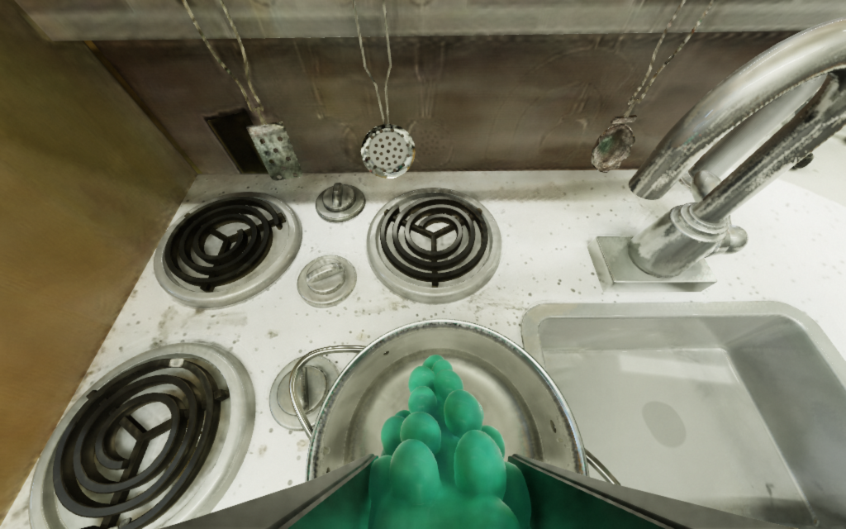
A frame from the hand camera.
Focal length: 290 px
- What is the projected distance from the fingertips to the hob knob located at [320, 273] along the approach direction? (in inches) Format: JSON
- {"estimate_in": 7.0}
- Say whether I should move up or down, in my camera's view, to point at the tap spout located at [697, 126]. Format: JSON
- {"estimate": "up"}
- How far do I shift left or right to line up with the hanging perforated slab located at [278, 129]? (in inches) Format: JSON Count right as positive.
- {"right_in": -4.8}
